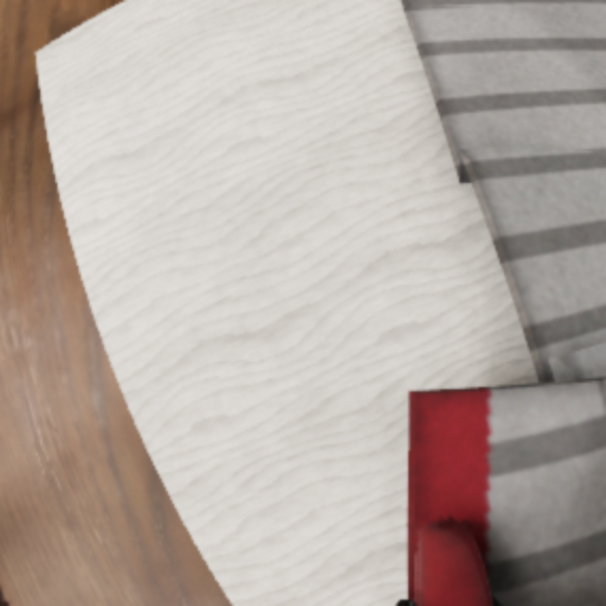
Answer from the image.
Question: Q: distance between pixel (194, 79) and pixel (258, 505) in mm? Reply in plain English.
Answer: The distance of pixel (194, 79) from pixel (258, 505) is about 150 millimetres.

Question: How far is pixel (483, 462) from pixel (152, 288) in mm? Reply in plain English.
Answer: The estimated distance from pixel (152, 288) to pixel (483, 462) is 114 millimetres.

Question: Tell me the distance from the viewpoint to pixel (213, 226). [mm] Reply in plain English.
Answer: Pixel (213, 226) lies at roughly 158 millimetres from the camera.

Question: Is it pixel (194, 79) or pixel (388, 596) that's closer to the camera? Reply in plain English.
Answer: Pixel (194, 79) and pixel (388, 596) differ in depth, and the closer of them is pixel (388, 596).

